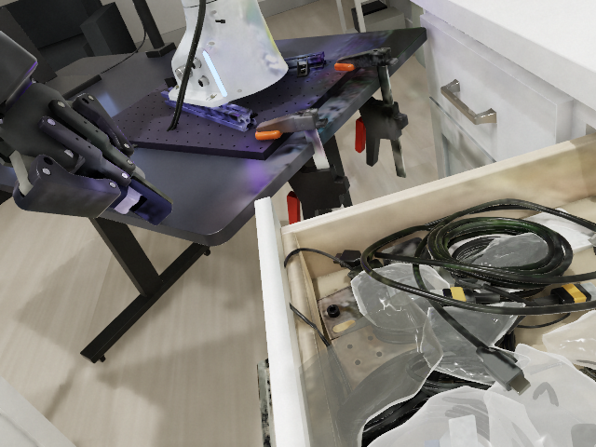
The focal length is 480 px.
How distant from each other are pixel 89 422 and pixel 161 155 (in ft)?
3.57

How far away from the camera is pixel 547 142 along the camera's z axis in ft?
1.89

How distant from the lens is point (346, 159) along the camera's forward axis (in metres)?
2.28

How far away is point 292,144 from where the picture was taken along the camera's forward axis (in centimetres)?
66.7

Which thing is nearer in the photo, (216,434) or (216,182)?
(216,182)

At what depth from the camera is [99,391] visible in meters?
1.56

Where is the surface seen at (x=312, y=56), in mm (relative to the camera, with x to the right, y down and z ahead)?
(25, -288, 826)

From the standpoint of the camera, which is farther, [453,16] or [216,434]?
[216,434]

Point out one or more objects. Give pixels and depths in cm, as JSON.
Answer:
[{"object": "plastic bag", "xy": [353, 395], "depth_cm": 33.9}]

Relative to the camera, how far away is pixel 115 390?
1.54 metres

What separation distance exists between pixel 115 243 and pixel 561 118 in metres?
1.40

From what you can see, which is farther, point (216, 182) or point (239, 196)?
point (216, 182)

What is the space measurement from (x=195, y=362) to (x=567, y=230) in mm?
1276

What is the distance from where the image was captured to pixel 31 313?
6.566 ft

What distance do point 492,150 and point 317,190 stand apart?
29.0 cm

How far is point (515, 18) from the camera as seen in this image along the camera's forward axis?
56.1cm

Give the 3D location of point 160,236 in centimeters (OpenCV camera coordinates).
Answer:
(-63.0, 5.8, 220.1)

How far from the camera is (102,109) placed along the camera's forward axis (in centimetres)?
37.2
